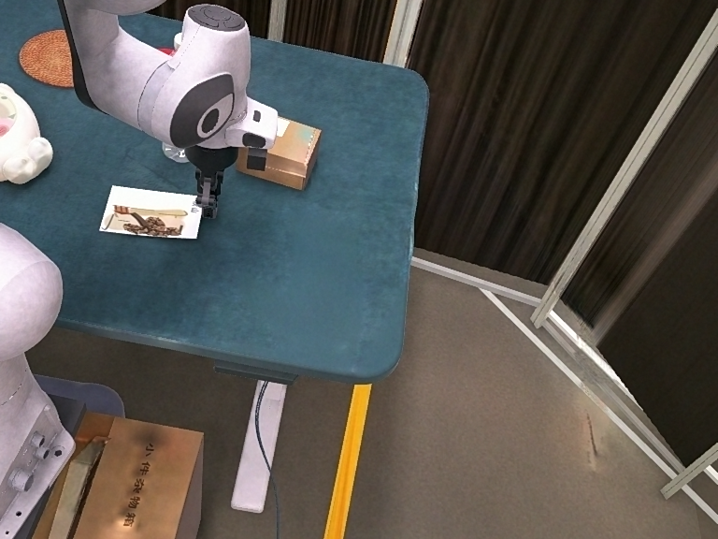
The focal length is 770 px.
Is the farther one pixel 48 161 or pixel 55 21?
pixel 55 21

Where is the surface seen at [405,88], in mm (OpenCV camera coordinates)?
(88, -345, 1465)

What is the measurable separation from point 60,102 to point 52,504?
650 mm

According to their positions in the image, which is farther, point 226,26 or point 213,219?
point 213,219

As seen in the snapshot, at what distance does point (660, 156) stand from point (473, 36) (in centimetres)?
45.5

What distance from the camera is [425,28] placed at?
155.3 centimetres

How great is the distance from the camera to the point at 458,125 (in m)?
1.71

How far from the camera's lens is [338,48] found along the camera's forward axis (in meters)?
1.84

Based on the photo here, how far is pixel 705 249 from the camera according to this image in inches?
60.64

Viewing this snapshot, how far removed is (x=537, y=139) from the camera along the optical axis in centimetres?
167.6

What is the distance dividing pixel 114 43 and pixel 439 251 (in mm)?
1251

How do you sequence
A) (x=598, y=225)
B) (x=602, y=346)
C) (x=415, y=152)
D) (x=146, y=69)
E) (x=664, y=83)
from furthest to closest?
1. (x=602, y=346)
2. (x=598, y=225)
3. (x=664, y=83)
4. (x=415, y=152)
5. (x=146, y=69)

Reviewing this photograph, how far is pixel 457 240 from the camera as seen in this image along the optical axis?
1.97m

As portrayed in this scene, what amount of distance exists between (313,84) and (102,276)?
1.854 feet

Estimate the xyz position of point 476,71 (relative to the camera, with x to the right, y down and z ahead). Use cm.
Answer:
(24.4, -41.0, 159.3)

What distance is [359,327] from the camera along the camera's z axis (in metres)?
1.10

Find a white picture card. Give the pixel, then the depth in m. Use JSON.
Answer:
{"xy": [123, 212], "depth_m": 1.155}

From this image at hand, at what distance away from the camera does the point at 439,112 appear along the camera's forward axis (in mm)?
1694
